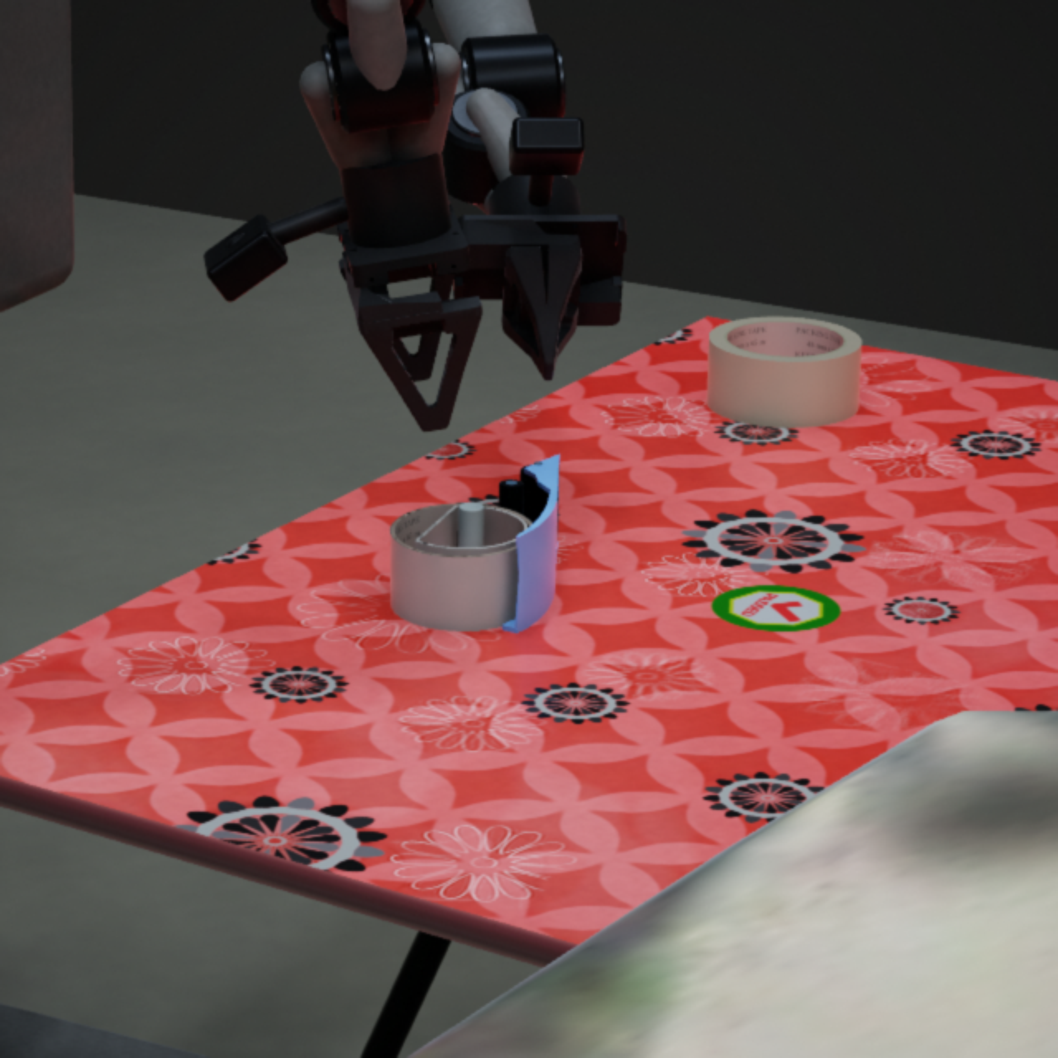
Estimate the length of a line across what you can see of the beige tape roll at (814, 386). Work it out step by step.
True size ~ 10.1 cm
Edge pixels: (707, 372), (861, 372)
Size in pixels = 861 - 707 = 154 px
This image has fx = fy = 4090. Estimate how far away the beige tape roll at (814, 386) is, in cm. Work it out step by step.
Depth = focal length * true size / size in pixels = 4090 * 10.1 / 154 = 268.2 cm
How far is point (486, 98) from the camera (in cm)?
250.6
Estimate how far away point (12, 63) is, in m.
2.560
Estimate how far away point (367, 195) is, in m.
2.234
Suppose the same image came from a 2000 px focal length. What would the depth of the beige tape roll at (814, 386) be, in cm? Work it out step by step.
Depth = focal length * true size / size in pixels = 2000 * 10.1 / 154 = 131.2 cm
